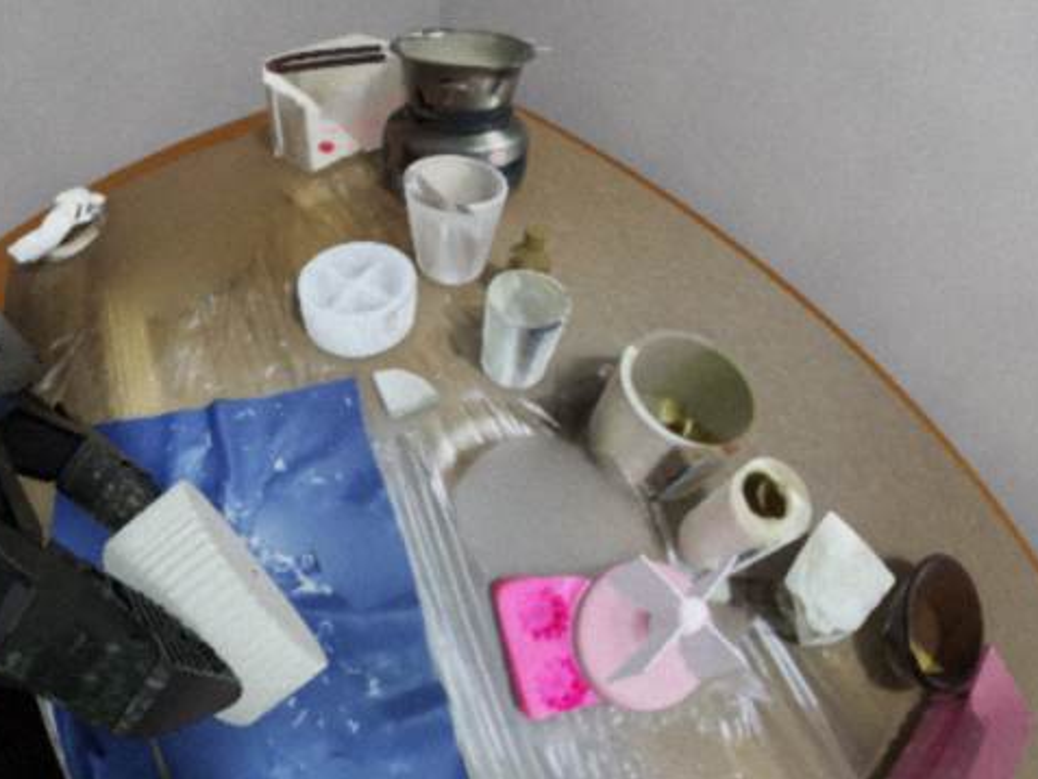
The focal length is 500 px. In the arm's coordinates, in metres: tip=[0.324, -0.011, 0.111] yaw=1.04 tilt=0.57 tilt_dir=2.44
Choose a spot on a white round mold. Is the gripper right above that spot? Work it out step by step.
White round mold: at (338, 290)
Going straight down, the gripper lands at: (461, 720)
Gap right in the picture ≈ -0.107 m
Gap up in the picture ≈ 0.292 m
Picture right, in the arm's axes = (cos(yaw), sin(yaw)) = (cos(1.04), sin(1.04)) = (0.506, 0.862)
Picture up, in the arm's axes = (-sin(yaw), cos(yaw)) = (-0.862, 0.506)
Move = gap right × picture right + gap up × picture up = -0.107 × (0.506, 0.862) + 0.292 × (-0.862, 0.506) = (-0.306, 0.056) m
New position = tip + move = (0.324, -0.011) + (-0.306, 0.056) = (0.018, 0.045) m
Distance to move = √((-0.306)² + 0.056²) = 0.311 m
Lined up (within 0.02 m)? 0.311 ≥ 0.02, so no
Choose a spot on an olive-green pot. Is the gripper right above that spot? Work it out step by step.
Olive-green pot: at (680, 444)
Going straight down, the gripper lands at: (461, 720)
Gap right in the picture ≈ 0.116 m
Gap up in the picture ≈ 0.142 m
Picture right, in the arm's axes = (cos(yaw), sin(yaw)) = (cos(1.04), sin(1.04)) = (0.506, 0.862)
Picture up, in the arm's axes = (-sin(yaw), cos(yaw)) = (-0.862, 0.506)
Move = gap right × picture right + gap up × picture up = 0.116 × (0.506, 0.862) + 0.142 × (-0.862, 0.506) = (-0.064, 0.172) m
New position = tip + move = (0.324, -0.011) + (-0.064, 0.172) = (0.260, 0.161) m
Distance to move = √((-0.064)² + 0.172²) = 0.184 m
Lined up (within 0.02 m)? 0.184 ≥ 0.02, so no
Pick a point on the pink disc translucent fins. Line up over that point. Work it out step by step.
Pink disc translucent fins: at (623, 619)
Going straight down, the gripper lands at: (461, 720)
Gap right in the picture ≈ 0.087 m
Gap up in the picture ≈ 0.055 m
Picture right, in the arm's axes = (cos(yaw), sin(yaw)) = (cos(1.04), sin(1.04)) = (0.506, 0.862)
Picture up, in the arm's axes = (-sin(yaw), cos(yaw)) = (-0.862, 0.506)
Move = gap right × picture right + gap up × picture up = 0.087 × (0.506, 0.862) + 0.055 × (-0.862, 0.506) = (-0.003, 0.103) m
New position = tip + move = (0.324, -0.011) + (-0.003, 0.103) = (0.321, 0.092) m
Distance to move = √((-0.003)² + 0.103²) = 0.103 m
Lined up to begin with (within 0.02 m)? 0.103 ≥ 0.02, so no
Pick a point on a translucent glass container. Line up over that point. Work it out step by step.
Translucent glass container: at (534, 310)
Going straight down, the gripper lands at: (461, 720)
Gap right in the picture ≈ 0.043 m
Gap up in the picture ≈ 0.268 m
Picture right, in the arm's axes = (cos(yaw), sin(yaw)) = (cos(1.04), sin(1.04)) = (0.506, 0.862)
Picture up, in the arm's axes = (-sin(yaw), cos(yaw)) = (-0.862, 0.506)
Move = gap right × picture right + gap up × picture up = 0.043 × (0.506, 0.862) + 0.268 × (-0.862, 0.506) = (-0.209, 0.173) m
New position = tip + move = (0.324, -0.011) + (-0.209, 0.173) = (0.115, 0.162) m
Distance to move = √((-0.209)² + 0.173²) = 0.271 m
Lined up to begin with (within 0.02 m)? 0.271 ≥ 0.02, so no
